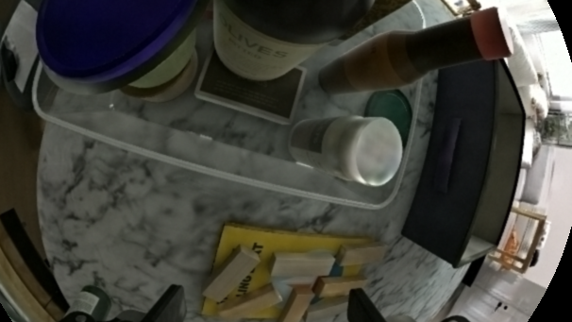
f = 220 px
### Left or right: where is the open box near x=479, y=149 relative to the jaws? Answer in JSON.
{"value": "right"}

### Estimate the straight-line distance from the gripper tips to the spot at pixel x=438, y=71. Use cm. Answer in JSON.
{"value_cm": 38.3}

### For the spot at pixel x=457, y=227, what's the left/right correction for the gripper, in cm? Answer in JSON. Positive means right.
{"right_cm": 23.7}

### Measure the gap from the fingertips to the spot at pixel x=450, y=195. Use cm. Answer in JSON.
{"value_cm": 26.4}

